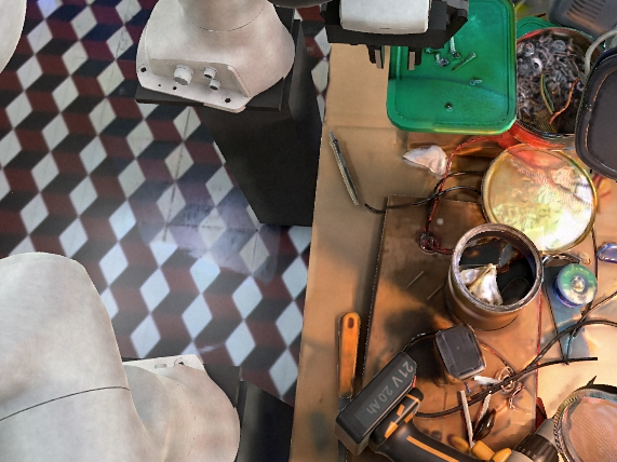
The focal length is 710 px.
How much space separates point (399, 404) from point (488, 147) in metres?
0.355

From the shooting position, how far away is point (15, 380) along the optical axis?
48.9cm

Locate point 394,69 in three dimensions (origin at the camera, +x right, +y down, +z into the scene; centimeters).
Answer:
(8.9, -16.6, 71.8)

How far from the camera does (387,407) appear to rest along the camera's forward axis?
756mm

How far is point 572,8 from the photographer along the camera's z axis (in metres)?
0.850

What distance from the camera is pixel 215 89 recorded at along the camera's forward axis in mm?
972

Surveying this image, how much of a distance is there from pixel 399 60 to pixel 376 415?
36.9 centimetres

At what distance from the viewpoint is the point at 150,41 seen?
3.161 feet

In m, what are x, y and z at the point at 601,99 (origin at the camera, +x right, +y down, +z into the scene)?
(0.267, -0.119, 0.620)

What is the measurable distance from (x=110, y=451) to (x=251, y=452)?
455mm

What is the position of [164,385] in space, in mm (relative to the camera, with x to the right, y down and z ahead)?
(-128, 140, 676)

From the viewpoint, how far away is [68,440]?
500 mm

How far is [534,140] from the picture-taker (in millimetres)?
810

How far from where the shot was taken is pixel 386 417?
758 mm

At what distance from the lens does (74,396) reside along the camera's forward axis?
515 millimetres
